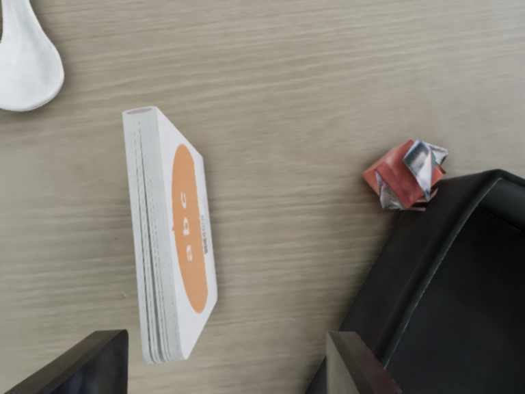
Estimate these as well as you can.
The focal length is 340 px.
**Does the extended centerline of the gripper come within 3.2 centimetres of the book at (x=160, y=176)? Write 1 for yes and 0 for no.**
0

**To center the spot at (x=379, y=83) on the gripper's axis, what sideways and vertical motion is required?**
right: 8.6 centimetres, up: 12.1 centimetres

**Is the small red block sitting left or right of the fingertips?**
right

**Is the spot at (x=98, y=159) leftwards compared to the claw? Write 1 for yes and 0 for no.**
1

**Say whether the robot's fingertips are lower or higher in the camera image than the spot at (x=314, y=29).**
lower

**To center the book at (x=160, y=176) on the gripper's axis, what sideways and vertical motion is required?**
left: 2.7 centimetres, up: 4.9 centimetres

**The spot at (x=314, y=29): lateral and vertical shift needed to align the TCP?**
right: 4.3 centimetres, up: 15.7 centimetres

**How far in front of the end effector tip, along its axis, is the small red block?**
10.9 centimetres

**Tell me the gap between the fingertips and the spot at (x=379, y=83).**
20.3 centimetres

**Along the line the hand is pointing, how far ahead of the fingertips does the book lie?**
3.5 centimetres

